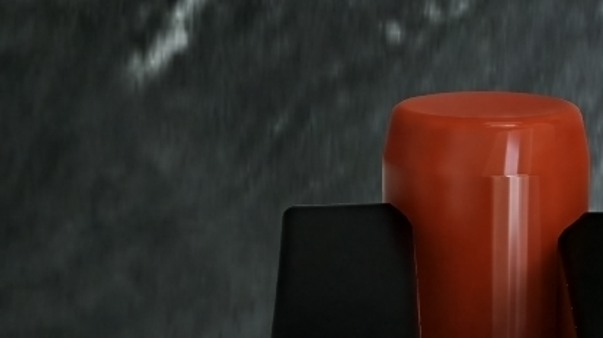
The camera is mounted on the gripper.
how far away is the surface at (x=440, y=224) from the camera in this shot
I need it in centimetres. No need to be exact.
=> 7 centimetres
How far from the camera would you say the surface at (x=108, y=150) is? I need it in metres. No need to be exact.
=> 0.32 metres
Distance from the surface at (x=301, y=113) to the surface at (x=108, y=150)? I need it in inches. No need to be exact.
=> 2 inches
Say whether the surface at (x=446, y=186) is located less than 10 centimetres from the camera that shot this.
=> yes
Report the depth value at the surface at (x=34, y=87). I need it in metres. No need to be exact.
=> 0.32 metres
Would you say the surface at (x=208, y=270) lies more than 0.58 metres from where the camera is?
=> no
